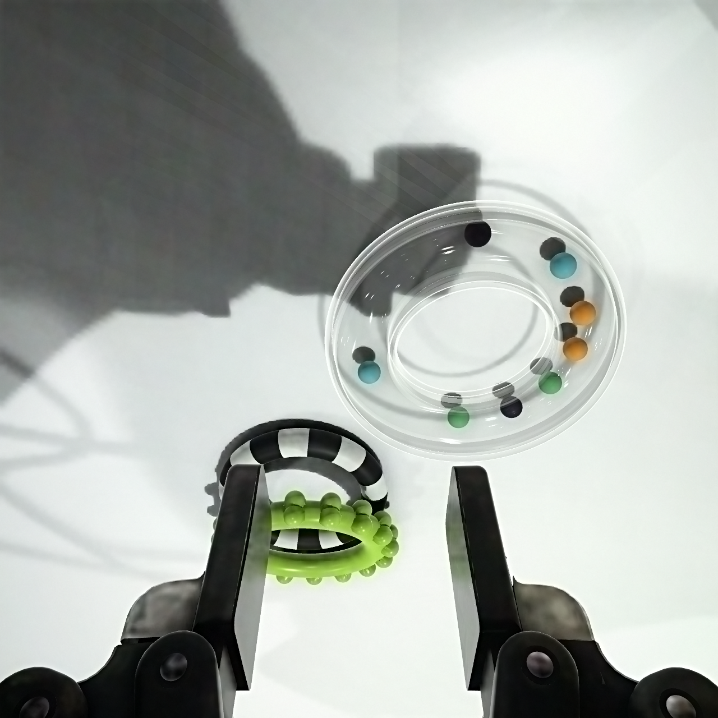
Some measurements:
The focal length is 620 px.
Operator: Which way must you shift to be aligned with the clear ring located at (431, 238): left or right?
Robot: right
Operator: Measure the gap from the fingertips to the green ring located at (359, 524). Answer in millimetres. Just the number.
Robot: 74
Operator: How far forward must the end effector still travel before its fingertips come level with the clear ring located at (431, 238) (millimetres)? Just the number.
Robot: 45
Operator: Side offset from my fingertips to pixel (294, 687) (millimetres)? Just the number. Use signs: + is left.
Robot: +33
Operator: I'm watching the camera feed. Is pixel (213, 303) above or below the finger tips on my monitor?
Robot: above
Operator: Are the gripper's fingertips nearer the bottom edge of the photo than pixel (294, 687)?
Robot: no
